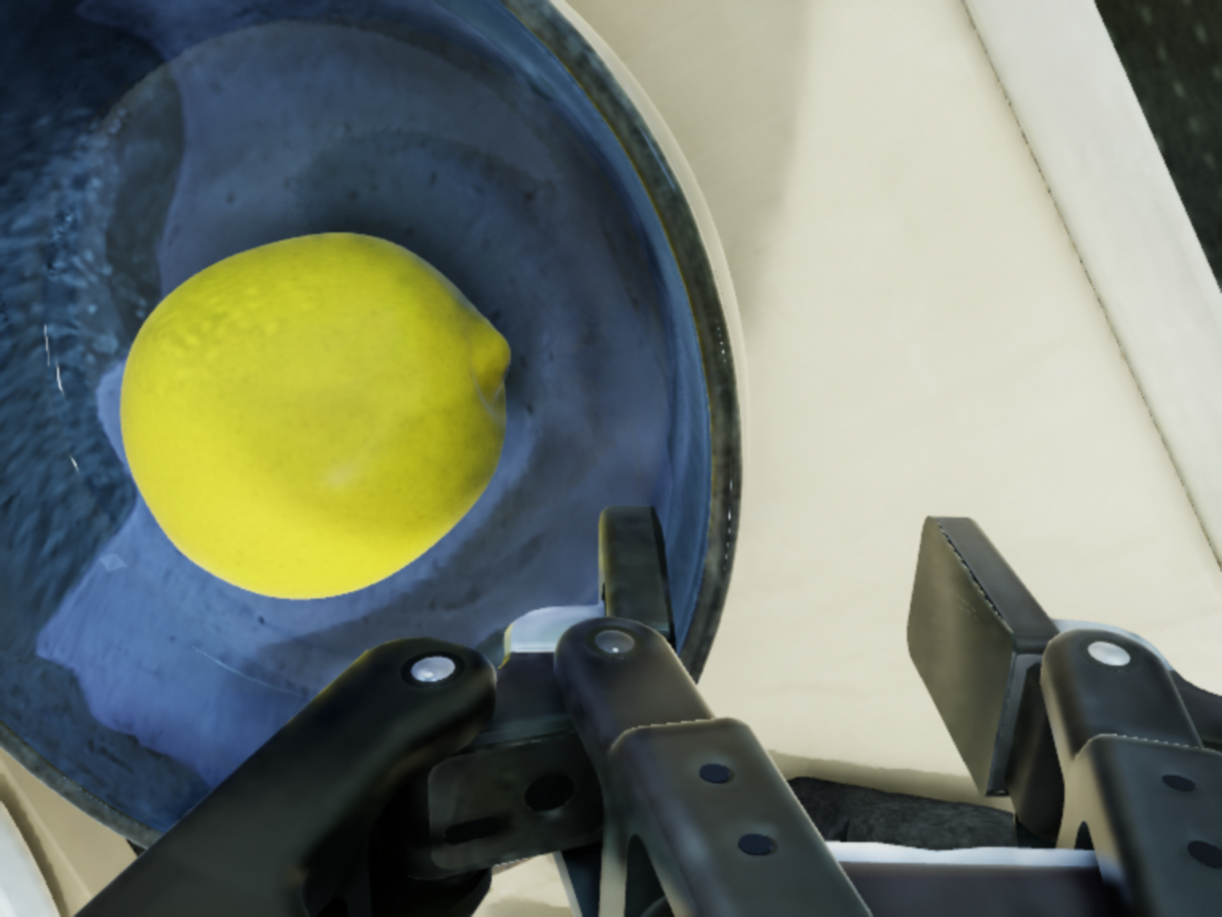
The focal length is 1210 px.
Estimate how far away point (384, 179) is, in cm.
23.9
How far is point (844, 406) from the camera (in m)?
0.242
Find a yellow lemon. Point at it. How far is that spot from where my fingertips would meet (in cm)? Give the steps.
Where the fingertips would meet: pixel (782, 568), depth: about 17.3 cm
Yellow lemon: pixel (298, 437), depth: about 19.5 cm
Ahead = object depth - fingertip depth = 19.5 - 17.3 = 2.2 cm
Right of the fingertips: about -7.5 cm
Down from the fingertips: about -1.9 cm
Straight-line distance = sqrt(ahead^2 + right^2 + down^2) = sqrt(2.2^2 + (-7.5)^2 + (-1.9)^2) = 8.0 cm
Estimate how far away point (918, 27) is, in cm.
21.7
